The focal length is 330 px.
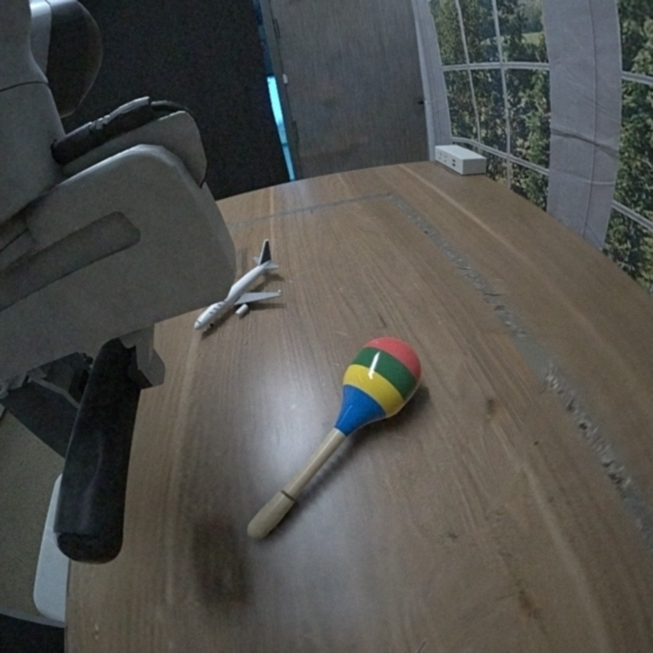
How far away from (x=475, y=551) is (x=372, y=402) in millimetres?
134

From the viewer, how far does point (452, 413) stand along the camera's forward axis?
0.254m

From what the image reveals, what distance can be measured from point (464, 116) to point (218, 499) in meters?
0.896

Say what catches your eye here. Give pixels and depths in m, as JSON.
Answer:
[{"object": "white toy airplane", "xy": [252, 279], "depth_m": 0.415}, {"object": "white box", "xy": [477, 165], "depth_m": 0.652}, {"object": "colourful toy maraca", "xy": [383, 388], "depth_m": 0.230}]

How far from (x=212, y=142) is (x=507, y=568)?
201.4 cm

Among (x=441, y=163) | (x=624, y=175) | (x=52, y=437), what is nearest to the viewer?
(x=624, y=175)

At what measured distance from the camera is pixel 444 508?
0.198 metres

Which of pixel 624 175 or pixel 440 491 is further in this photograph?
pixel 624 175

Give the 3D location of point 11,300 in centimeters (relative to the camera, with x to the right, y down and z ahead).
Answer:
(-14.8, -1.2, 10.3)

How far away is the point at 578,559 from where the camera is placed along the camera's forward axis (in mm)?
139

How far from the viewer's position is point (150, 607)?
15.7 centimetres

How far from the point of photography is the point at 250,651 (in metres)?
0.135

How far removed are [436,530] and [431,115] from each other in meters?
1.003

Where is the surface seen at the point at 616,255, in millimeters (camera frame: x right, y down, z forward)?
(453, -111, 363)

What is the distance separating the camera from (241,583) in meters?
0.175

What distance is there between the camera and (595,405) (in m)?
0.223

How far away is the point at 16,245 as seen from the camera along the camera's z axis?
84 mm

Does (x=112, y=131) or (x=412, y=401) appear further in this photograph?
(x=412, y=401)
